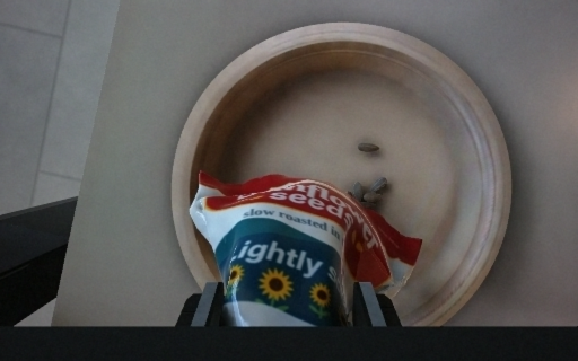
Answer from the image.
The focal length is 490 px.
Prompt: what is distance between the point at (37, 222) and the point at (555, 156)
Give it in mm. Return JSON.
Response: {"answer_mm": 465}

Prompt: Where along the depth axis is the point at (298, 152), counting from the camera? Give it in mm. Return JSON.
Response: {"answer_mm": 338}

Prompt: which is nearer, the point at (270, 208) or the point at (8, 316)
Return JSON.
Response: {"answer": "point at (270, 208)"}

Prompt: Hey, which is nearer the camera, the point at (37, 222) or the point at (555, 156)? Return JSON.
Response: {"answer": "point at (555, 156)"}

